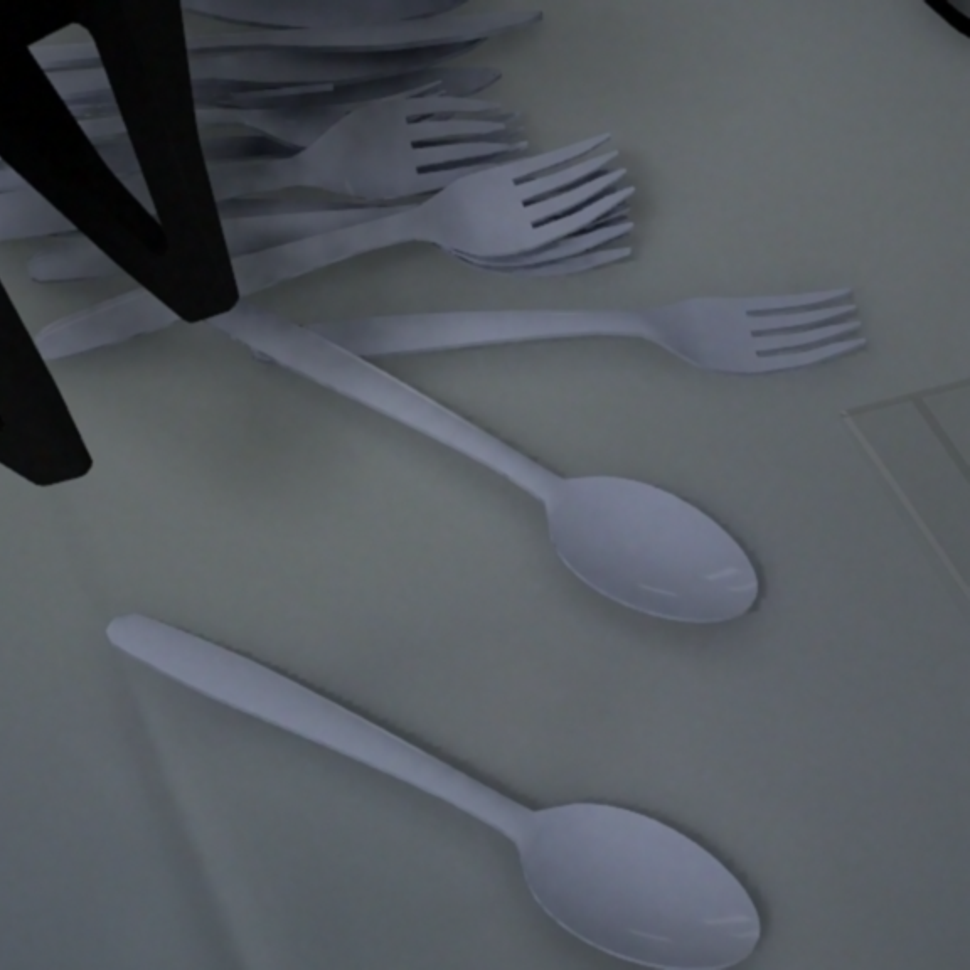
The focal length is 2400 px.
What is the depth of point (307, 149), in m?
0.584
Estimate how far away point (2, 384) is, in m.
0.395
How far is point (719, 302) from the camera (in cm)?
58.2
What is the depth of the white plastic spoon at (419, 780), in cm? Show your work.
True span ≈ 14.9 cm
Edges: (109, 626), (753, 947)
Span in the image = √((753 - 109)² + (947 - 626)²) = 720 px
Distance from the camera = focal length × true span / span in the image = 2400 × 14.9 / 720 = 49.7 cm
